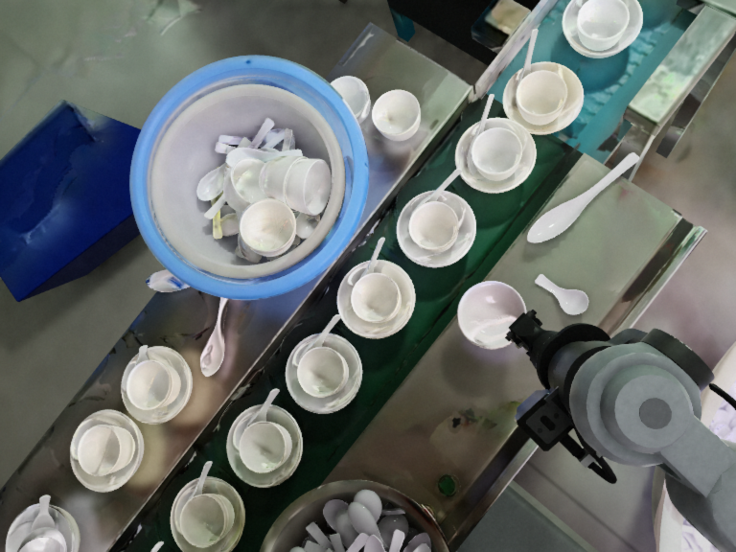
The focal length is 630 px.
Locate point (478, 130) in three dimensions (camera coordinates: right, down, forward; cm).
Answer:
(16.1, -21.1, 91.9)

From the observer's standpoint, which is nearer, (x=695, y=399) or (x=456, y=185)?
(x=695, y=399)

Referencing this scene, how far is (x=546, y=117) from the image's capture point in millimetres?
897

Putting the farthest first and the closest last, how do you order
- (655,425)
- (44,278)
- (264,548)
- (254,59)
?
(44,278), (254,59), (264,548), (655,425)

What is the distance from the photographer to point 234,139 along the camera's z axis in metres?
0.971

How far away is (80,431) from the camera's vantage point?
935 millimetres

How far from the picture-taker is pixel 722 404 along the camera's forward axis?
4.392ft

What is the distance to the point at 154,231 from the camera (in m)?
0.892

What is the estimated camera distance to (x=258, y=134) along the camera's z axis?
0.954m

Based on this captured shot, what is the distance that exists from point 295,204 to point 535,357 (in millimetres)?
389

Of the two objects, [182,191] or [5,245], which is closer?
[182,191]

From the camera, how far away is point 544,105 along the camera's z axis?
37.29 inches

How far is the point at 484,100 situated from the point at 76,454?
0.814 metres

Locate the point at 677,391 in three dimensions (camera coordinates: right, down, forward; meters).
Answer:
(0.222, 0.083, 0.456)

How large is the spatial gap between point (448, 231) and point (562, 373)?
16.31 inches

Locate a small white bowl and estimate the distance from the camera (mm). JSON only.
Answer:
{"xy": [483, 315], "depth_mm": 845}

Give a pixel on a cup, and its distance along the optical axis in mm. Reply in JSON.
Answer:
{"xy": [537, 107], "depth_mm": 949}

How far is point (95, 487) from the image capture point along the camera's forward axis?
0.911 metres

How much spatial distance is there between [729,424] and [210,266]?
1.130 m
